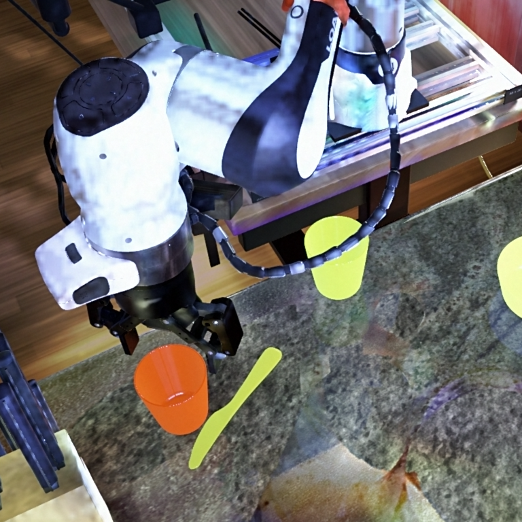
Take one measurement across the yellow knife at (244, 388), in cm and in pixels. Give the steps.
Real span ≈ 16.5 cm
Endpoints: (189, 461), (275, 348)
Span in pixels = sqrt((275 - 189)^2 + (461 - 348)^2) = 142 px
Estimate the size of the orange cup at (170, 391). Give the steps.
Real span ≈ 9.9 cm
Endpoints: (168, 344), (173, 434)
Span in pixels = sqrt((173 - 168)^2 + (434 - 344)^2) = 90 px
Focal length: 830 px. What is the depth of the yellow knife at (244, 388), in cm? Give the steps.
Depth = focal length * real span / span in pixels = 830 * 16.5 / 142 = 96.4 cm
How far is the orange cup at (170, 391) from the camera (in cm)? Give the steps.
Depth = focal length * real span / span in pixels = 830 * 9.9 / 90 = 91.3 cm
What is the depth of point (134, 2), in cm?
149.6
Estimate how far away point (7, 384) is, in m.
0.62
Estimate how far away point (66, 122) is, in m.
0.59
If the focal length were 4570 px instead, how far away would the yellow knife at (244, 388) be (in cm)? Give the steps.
Depth = focal length * real span / span in pixels = 4570 * 16.5 / 142 = 531.0 cm
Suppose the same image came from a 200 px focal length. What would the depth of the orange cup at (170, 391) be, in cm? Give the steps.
Depth = focal length * real span / span in pixels = 200 * 9.9 / 90 = 22.0 cm
